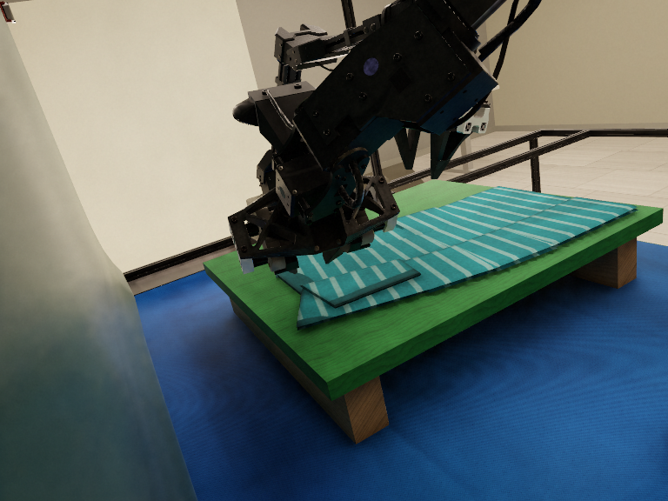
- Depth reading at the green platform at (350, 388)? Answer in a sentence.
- It's roughly 41.7 cm from the lens.
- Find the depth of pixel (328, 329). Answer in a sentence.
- I'd say 48.7 cm.
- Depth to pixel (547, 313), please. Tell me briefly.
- 60.3 cm, roughly.
